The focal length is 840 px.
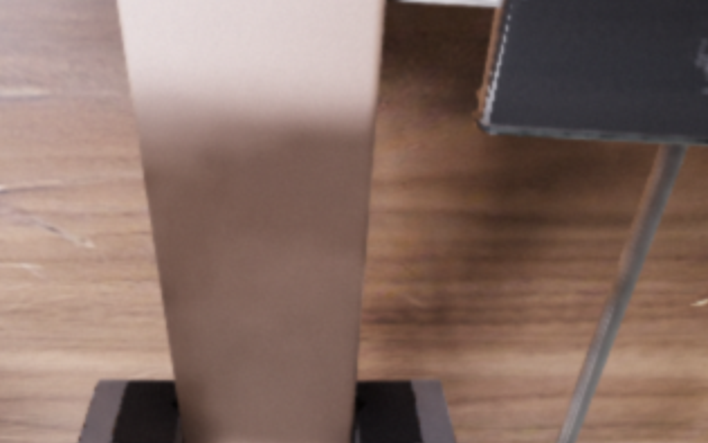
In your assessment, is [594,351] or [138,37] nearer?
[138,37]

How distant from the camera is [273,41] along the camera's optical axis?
3.43 inches

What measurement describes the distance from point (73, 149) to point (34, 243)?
0.04 meters

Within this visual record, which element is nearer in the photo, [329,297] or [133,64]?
[133,64]

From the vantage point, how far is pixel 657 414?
0.28 metres

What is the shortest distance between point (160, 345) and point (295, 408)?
0.424 ft

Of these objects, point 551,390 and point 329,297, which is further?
point 551,390

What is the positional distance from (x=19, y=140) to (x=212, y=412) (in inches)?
4.00

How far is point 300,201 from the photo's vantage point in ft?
0.33

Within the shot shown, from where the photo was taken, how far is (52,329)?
239 mm

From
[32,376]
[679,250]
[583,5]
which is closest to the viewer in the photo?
[583,5]

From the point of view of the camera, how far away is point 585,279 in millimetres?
235

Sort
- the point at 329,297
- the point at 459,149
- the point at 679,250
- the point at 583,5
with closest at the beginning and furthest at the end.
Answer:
the point at 583,5, the point at 329,297, the point at 459,149, the point at 679,250

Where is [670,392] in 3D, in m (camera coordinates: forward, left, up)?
(0.270, -0.100, -0.054)

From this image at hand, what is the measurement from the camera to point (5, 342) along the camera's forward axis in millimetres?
242

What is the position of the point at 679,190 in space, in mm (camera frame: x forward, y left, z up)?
(216, -81, 8)

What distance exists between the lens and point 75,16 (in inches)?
6.92

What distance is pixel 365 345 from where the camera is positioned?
0.25 m

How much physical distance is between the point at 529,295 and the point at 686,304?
45 millimetres

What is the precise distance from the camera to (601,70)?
3.48 inches

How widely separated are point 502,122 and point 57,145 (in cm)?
13.6

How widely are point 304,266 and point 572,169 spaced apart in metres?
0.12

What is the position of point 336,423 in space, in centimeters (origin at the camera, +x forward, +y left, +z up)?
(12.8, 0.3, -3.1)
